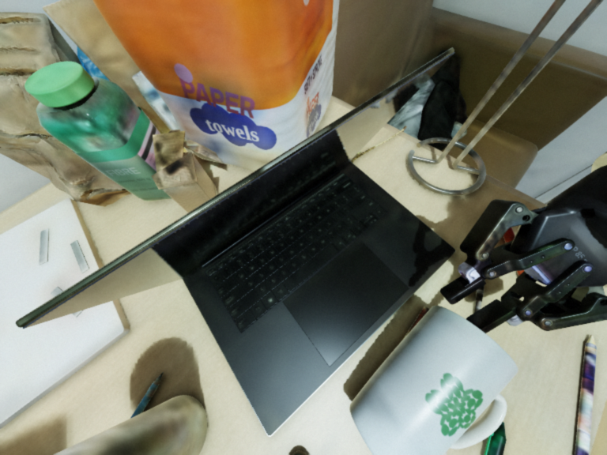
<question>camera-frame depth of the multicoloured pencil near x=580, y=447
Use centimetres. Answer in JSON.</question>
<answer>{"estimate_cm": 22.8}</answer>
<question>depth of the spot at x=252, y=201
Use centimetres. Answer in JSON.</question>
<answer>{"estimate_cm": 17.7}</answer>
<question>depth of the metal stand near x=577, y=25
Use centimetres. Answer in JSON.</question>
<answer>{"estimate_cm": 20.7}</answer>
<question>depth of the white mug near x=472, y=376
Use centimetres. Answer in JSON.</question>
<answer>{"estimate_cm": 19.0}</answer>
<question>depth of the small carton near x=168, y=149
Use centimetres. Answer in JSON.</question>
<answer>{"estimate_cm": 30.1}</answer>
